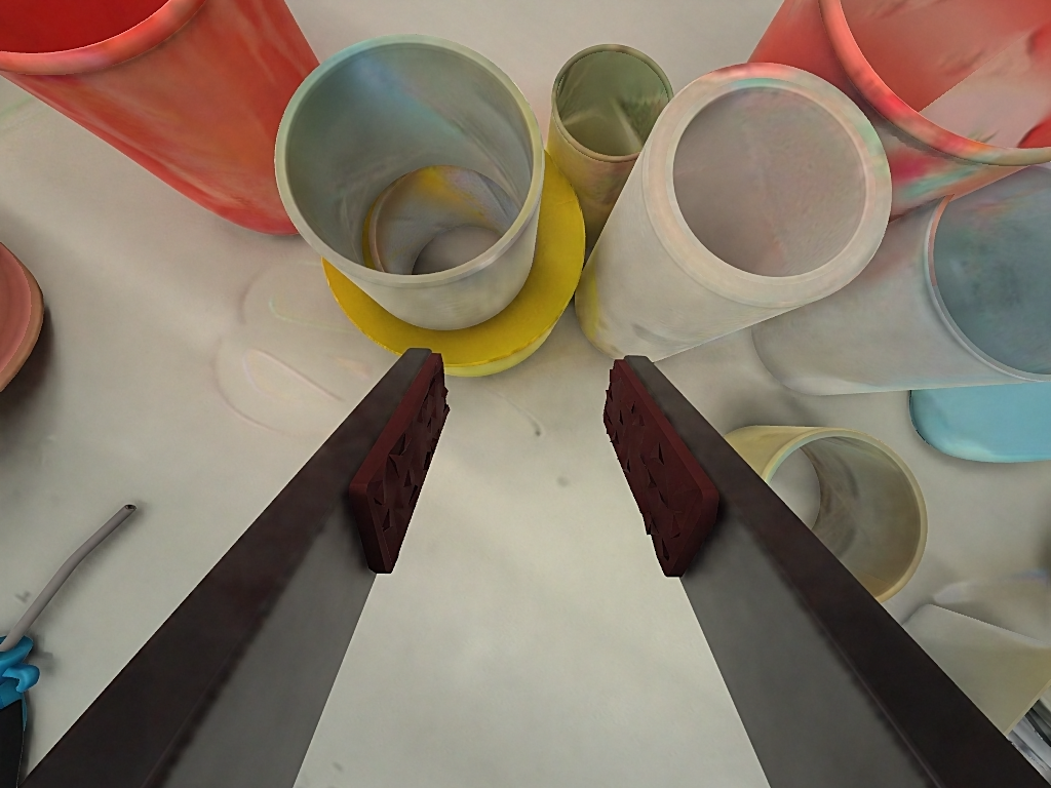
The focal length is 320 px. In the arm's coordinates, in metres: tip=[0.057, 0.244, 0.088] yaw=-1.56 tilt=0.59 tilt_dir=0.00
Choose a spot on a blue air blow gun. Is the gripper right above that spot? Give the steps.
Blue air blow gun: at (15, 648)
Spot straight below the gripper: (517, 405)
Error right in the image ~ -0.289 m
Error up in the image ~ -0.149 m
Image right, in the arm's axes = (cos(yaw), sin(yaw)) = (cos(-1.56), sin(-1.56)) = (0.011, -1.000)
Image up, in the arm's axes = (-sin(yaw), cos(yaw)) = (1.000, 0.011)
Move = error right * image right + error up * image up = -0.289 * (0.011, -1.000) + (-0.149) * (1.000, 0.011) = (-0.152, 0.287) m
New position = tip + move = (0.057, 0.244) + (-0.152, 0.287) = (-0.095, 0.531) m
Length of the move = sqrt((-0.152)**2 + 0.287**2) = 0.325 m
Lined up (within 0.02 m)? 0.325 >= 0.02, so no
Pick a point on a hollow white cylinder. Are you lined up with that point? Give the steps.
Hollow white cylinder: at (750, 191)
Spot straight below the gripper: (517, 405)
Error right in the image ~ 0.104 m
Error up in the image ~ 0.099 m
Image right, in the arm's axes = (cos(yaw), sin(yaw)) = (cos(-1.56), sin(-1.56)) = (0.011, -1.000)
Image up, in the arm's axes = (-sin(yaw), cos(yaw)) = (1.000, 0.011)
Move = error right * image right + error up * image up = 0.104 * (0.011, -1.000) + 0.099 * (1.000, 0.011) = (0.100, -0.103) m
New position = tip + move = (0.057, 0.244) + (0.100, -0.103) = (0.157, 0.141) m
Length of the move = sqrt(0.100**2 + (-0.103)**2) = 0.144 m
Lined up (within 0.02 m)? 0.144 >= 0.02, so no
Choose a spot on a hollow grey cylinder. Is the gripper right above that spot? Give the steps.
Hollow grey cylinder: at (339, 132)
Spot straight below the gripper: (517, 405)
Error right in the image ~ -0.075 m
Error up in the image ~ 0.103 m
Image right, in the arm's axes = (cos(yaw), sin(yaw)) = (cos(-1.56), sin(-1.56)) = (0.011, -1.000)
Image up, in the arm's axes = (-sin(yaw), cos(yaw)) = (1.000, 0.011)
Move = error right * image right + error up * image up = -0.075 * (0.011, -1.000) + 0.103 * (1.000, 0.011) = (0.102, 0.076) m
New position = tip + move = (0.057, 0.244) + (0.102, 0.076) = (0.159, 0.320) m
Length of the move = sqrt(0.102**2 + 0.076**2) = 0.127 m
Lined up (within 0.02 m)? 0.127 >= 0.02, so no
